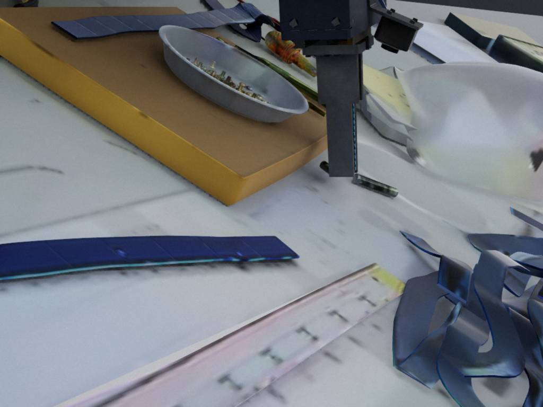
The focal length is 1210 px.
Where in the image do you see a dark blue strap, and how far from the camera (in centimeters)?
(36, 258), 50.3 centimeters

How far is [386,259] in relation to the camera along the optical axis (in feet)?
2.449

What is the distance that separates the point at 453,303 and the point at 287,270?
0.456ft

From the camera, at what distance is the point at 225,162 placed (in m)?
0.688

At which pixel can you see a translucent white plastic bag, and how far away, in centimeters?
(483, 124), 107.6 centimeters

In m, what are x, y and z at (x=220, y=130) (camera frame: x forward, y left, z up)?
(0.738, 0.031, 0.044)

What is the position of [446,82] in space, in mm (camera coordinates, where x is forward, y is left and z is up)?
(1137, -164, 114)

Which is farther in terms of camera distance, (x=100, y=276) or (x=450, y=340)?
(x=450, y=340)

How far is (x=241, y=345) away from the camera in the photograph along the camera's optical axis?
0.534 m

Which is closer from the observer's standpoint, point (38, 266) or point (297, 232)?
point (38, 266)

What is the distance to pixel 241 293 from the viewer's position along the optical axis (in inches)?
23.17

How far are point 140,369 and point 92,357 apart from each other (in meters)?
0.021

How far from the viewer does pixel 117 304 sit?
1.682ft

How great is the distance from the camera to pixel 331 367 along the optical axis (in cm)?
56.6

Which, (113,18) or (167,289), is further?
(113,18)

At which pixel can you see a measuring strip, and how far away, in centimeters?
(245,351), 53.1 centimeters

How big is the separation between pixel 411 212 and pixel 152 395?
441mm

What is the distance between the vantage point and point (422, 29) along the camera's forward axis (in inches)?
65.88

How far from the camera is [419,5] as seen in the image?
199.2cm

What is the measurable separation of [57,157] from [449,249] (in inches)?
12.59
